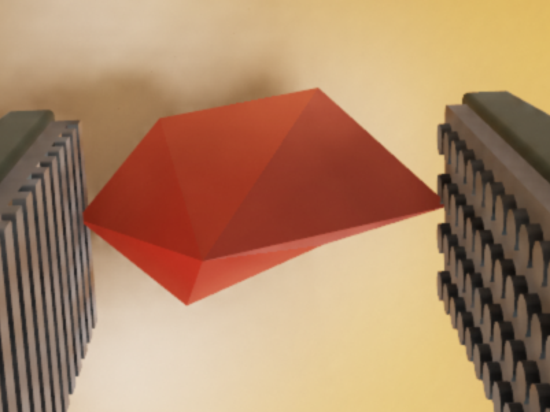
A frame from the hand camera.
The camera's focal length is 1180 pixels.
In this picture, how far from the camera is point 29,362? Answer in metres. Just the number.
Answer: 0.087
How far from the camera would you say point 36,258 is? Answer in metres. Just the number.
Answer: 0.092
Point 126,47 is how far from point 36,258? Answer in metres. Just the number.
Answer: 0.079
